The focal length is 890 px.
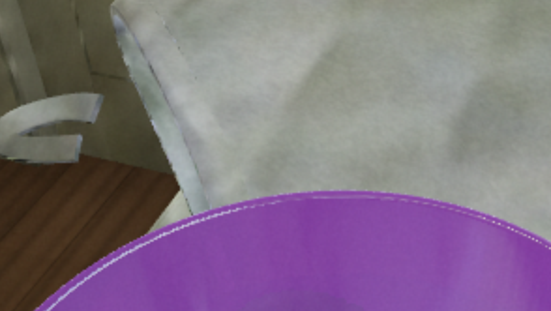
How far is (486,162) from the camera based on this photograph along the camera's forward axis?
0.857ft

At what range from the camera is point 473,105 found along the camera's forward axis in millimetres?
280

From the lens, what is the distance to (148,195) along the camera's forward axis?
1720 mm

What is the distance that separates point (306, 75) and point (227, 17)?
37 mm

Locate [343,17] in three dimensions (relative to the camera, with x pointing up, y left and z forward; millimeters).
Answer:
(47, -24, 306)

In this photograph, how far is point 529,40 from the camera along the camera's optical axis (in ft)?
1.017

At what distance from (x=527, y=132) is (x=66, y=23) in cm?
143.9

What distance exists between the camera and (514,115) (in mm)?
277

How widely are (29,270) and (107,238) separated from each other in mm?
142

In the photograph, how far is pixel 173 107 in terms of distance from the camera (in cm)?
25.9

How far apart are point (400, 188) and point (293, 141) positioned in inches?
1.30

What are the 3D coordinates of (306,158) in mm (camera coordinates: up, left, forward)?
(-1, -9, 250)

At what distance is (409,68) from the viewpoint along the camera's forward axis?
0.948ft

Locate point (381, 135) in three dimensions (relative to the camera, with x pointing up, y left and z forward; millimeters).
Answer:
(6, -31, 263)

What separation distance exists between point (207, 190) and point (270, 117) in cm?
3.5

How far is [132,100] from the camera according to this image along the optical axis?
5.501 feet

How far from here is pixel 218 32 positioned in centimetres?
28.9
